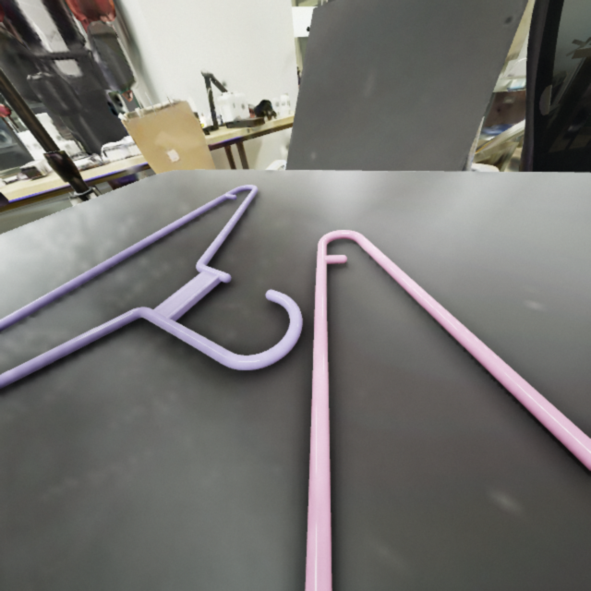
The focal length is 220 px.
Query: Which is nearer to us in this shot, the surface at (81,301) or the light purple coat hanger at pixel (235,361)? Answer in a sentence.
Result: The light purple coat hanger at pixel (235,361) sits closer.
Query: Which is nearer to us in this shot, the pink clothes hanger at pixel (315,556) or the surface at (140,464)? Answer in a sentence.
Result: The pink clothes hanger at pixel (315,556) sits closer.
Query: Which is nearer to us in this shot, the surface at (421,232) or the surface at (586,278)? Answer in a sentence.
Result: The surface at (586,278) sits closer.
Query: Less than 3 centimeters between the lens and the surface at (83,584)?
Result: no
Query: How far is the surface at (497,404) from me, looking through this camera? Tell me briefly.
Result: Depth: 8.5 centimeters.
